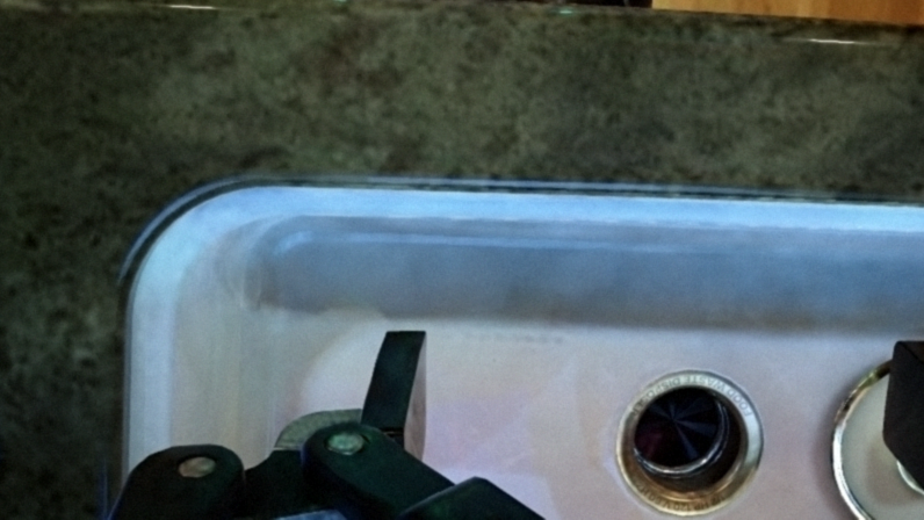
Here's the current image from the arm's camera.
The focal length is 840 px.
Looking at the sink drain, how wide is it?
Approx. 115 millimetres.
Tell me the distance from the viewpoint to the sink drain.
Approx. 703 millimetres.
